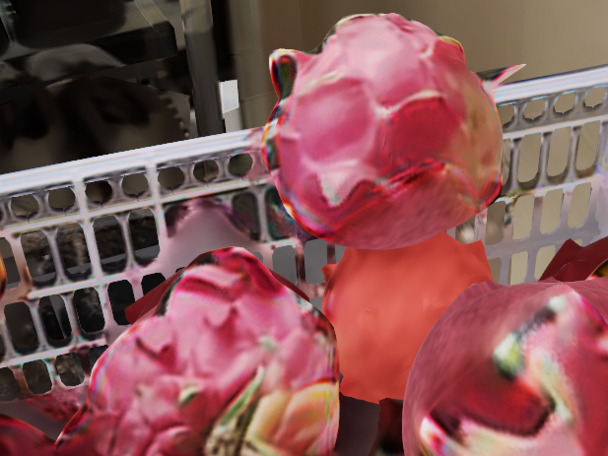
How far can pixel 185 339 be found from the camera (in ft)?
1.220

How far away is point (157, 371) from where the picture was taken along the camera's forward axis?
368 mm

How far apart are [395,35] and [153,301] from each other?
0.498ft

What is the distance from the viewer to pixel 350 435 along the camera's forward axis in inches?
19.54

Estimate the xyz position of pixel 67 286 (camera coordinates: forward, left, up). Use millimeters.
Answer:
(494, 110, -27)

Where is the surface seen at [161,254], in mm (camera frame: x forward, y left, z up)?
(501, 67, -13)

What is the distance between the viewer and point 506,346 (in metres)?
0.286

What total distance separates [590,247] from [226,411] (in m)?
0.198

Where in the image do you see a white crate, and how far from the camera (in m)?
(252, 206), 0.501 m

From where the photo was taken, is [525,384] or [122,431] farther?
[122,431]

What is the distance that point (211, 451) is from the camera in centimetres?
35.9

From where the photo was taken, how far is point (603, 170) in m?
0.546

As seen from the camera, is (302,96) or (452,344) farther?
(302,96)

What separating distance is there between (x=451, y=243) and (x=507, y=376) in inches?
7.45

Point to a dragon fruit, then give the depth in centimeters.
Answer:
(153, 426), 36.2 centimeters

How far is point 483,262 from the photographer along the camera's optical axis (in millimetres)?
483

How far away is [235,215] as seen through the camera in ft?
1.642

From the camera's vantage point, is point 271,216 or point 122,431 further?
point 271,216
